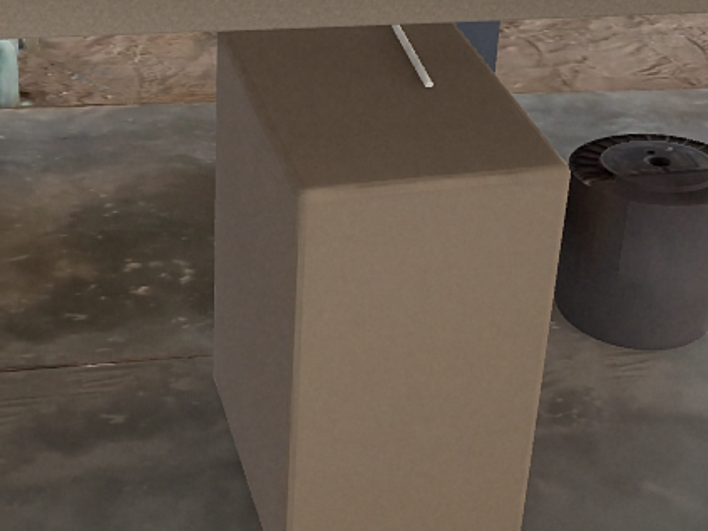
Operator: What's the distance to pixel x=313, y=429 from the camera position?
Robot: 1.70 m
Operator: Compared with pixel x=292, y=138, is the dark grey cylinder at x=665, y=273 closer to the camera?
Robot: no
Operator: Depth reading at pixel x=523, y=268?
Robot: 1.66 m
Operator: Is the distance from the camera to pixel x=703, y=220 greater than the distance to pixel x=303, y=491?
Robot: yes
